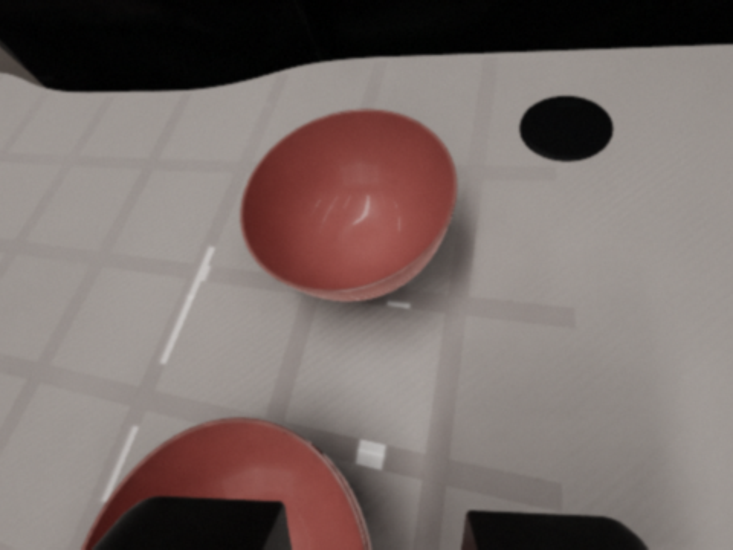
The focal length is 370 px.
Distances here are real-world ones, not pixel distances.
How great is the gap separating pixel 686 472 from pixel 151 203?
378 mm

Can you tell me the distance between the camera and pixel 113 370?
0.245 metres

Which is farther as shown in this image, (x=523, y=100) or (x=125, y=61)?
(x=125, y=61)

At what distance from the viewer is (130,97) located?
14.67 inches

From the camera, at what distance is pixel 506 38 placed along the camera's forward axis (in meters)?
0.545

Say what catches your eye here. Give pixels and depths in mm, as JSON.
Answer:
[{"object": "pink bowl", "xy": [390, 176], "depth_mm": 241}]

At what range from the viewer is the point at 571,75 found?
270mm

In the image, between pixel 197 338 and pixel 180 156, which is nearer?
pixel 197 338

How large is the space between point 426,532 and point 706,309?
18.3cm

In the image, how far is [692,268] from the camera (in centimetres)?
19.6

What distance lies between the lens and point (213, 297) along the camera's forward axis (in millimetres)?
253

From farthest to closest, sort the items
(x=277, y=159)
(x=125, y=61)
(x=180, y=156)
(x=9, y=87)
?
(x=125, y=61), (x=9, y=87), (x=180, y=156), (x=277, y=159)

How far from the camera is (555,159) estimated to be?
242 millimetres

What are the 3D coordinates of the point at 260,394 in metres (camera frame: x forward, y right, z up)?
(0.218, -0.062, -0.070)

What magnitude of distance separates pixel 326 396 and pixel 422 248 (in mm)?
102

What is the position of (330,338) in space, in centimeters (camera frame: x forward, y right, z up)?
(22.3, -2.1, -3.8)

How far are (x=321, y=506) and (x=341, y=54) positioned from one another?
2.207 feet

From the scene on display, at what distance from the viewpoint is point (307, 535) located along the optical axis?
0.589 ft
